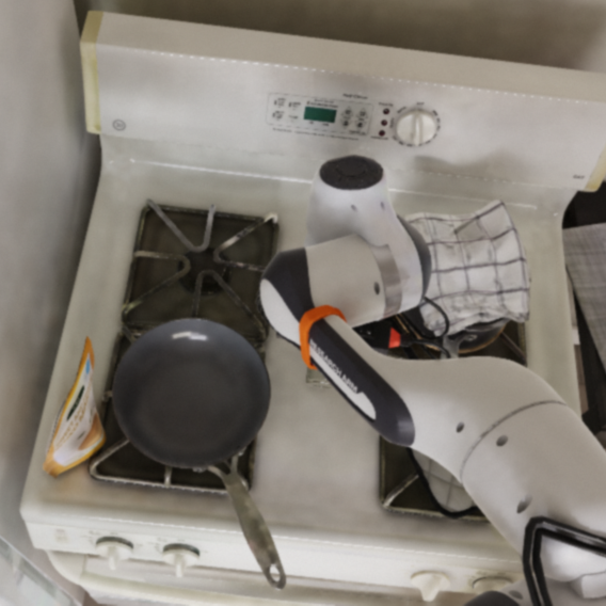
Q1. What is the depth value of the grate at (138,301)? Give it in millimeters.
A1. ~1135 millimeters

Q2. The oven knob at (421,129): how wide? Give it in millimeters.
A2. ~54 millimeters

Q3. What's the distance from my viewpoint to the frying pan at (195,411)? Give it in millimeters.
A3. ~1061 millimeters

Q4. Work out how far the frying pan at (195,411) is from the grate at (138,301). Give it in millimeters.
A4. ~185 millimeters

